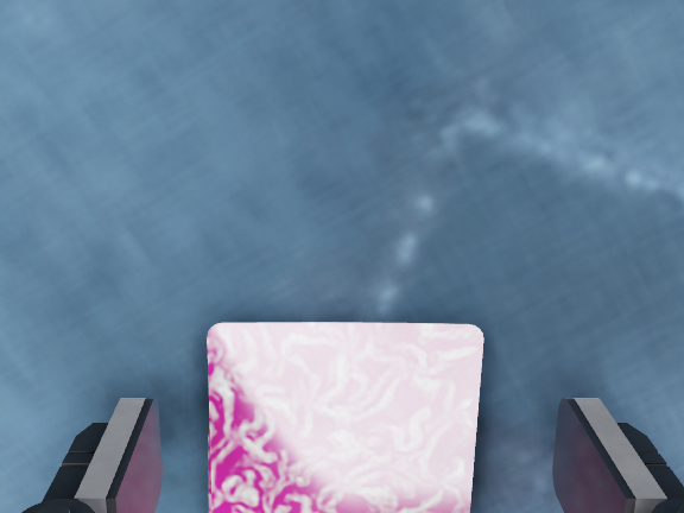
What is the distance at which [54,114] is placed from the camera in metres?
0.16

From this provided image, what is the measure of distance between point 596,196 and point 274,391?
0.252ft

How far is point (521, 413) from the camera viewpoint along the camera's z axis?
186 millimetres

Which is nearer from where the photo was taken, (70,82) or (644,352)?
(70,82)

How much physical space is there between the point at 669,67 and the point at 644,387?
2.67 inches

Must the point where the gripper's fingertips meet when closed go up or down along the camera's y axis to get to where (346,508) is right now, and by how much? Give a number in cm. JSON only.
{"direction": "down", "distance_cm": 2.0}

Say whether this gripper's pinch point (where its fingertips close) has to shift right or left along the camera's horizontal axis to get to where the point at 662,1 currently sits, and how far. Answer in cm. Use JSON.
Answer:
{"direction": "right", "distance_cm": 5.7}

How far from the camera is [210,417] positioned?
0.18 metres

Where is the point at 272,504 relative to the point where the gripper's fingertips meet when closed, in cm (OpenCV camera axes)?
(-1.8, 1.9, 1.0)

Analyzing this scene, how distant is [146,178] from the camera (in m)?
0.17

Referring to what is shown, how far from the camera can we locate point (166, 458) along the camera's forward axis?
0.612ft

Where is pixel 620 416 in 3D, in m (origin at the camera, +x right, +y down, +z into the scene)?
(0.061, 0.035, 0.187)

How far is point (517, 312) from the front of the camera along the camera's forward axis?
0.587 ft

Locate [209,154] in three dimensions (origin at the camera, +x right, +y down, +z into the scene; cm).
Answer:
(-2.6, -2.0, 16.6)

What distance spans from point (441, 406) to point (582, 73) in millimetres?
74

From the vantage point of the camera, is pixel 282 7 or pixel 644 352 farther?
pixel 644 352

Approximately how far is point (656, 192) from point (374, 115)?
5.9 cm

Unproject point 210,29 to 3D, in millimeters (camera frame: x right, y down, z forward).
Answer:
(-25, -43, 159)

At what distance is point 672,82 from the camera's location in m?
0.17

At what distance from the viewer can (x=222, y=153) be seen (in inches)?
6.54

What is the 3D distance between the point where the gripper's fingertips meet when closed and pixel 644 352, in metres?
0.06

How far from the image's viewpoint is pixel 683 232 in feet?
0.57

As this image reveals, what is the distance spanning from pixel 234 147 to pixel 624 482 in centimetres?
9.2

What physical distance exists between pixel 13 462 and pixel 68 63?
88 mm
